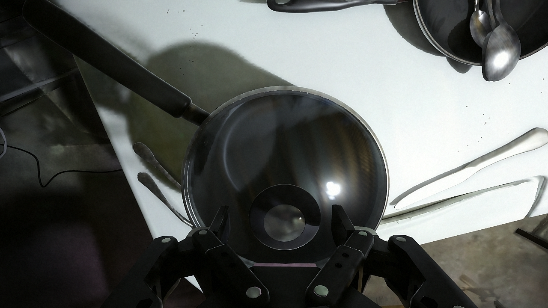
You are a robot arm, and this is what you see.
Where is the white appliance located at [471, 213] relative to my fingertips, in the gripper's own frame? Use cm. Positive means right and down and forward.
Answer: 32.1, 10.4, 21.5
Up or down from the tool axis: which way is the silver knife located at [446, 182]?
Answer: down
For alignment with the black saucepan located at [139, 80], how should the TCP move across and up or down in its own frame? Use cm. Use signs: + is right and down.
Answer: -11.8, -10.1
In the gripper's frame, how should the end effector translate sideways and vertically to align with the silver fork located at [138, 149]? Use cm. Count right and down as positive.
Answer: -19.1, -1.4
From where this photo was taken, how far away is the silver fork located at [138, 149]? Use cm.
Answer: 36.1
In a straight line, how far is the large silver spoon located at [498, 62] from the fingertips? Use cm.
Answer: 30.5
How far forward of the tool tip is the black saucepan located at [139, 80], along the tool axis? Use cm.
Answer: 4.4
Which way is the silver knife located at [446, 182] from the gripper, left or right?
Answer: right
